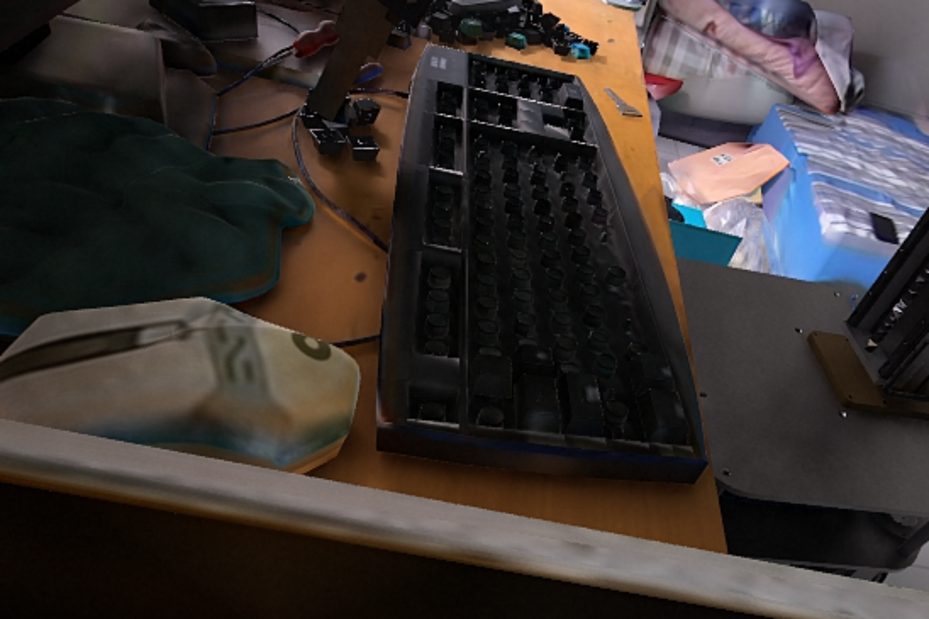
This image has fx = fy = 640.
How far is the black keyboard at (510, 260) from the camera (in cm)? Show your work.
True span ≈ 16.2 cm
Endpoints: (388, 248), (666, 277)
Span in the image = sqrt((666 - 388)^2 + (277 - 248)^2) = 280 px
Depth = focal length * true span / span in the image = 640 * 16.2 / 280 = 37.0 cm
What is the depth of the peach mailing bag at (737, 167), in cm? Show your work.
True span ≈ 35.5 cm
Endpoints: (681, 187), (781, 153)
Span in the image = sqrt((781 - 681)^2 + (187 - 153)^2) = 106 px
Depth = focal length * true span / span in the image = 640 * 35.5 / 106 = 214.3 cm
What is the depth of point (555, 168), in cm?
45.6
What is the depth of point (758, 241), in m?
1.998
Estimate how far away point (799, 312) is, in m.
1.152
